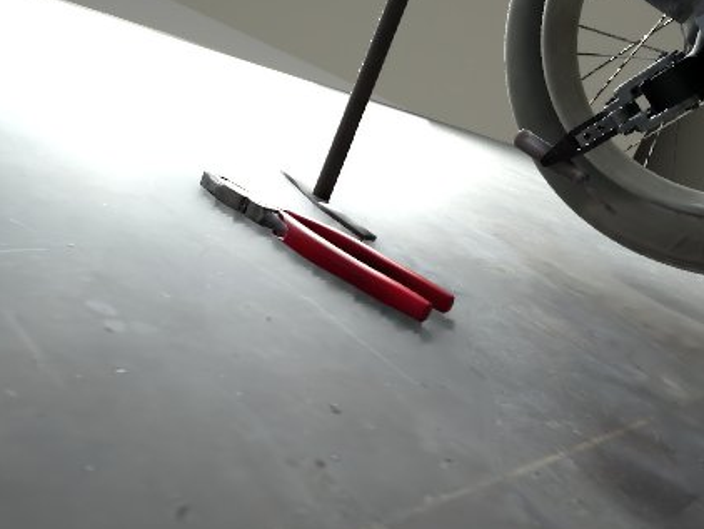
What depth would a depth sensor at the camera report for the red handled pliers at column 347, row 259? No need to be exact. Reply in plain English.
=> 50cm, roughly.
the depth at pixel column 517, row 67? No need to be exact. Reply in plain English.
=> It's about 85cm away.
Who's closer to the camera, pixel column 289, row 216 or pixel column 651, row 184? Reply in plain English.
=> That's pixel column 289, row 216.
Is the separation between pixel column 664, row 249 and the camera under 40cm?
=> Nope
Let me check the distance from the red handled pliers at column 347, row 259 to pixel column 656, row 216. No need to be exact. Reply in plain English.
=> approx 42cm
